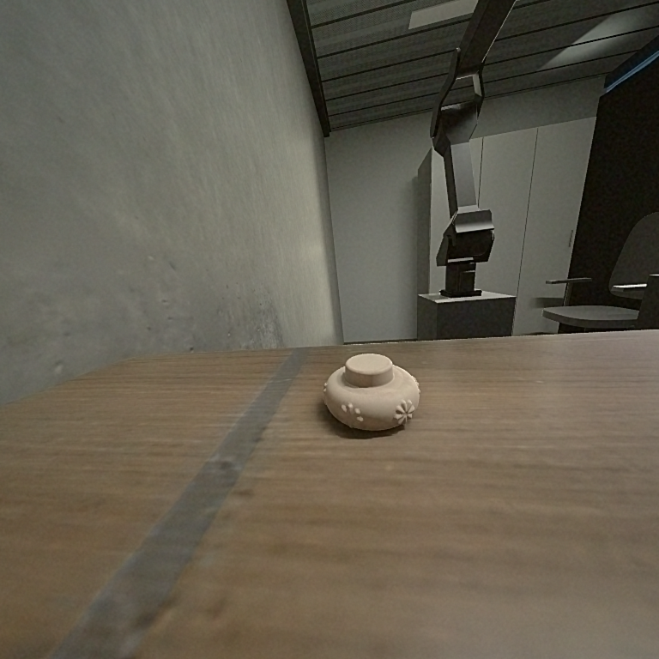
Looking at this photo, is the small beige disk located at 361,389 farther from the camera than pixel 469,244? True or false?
False.
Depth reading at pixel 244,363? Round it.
21 centimetres.
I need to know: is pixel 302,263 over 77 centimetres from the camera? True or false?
True.
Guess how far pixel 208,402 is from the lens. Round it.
Close to 14 centimetres.
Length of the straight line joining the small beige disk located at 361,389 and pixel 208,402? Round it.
Just about 11 centimetres.
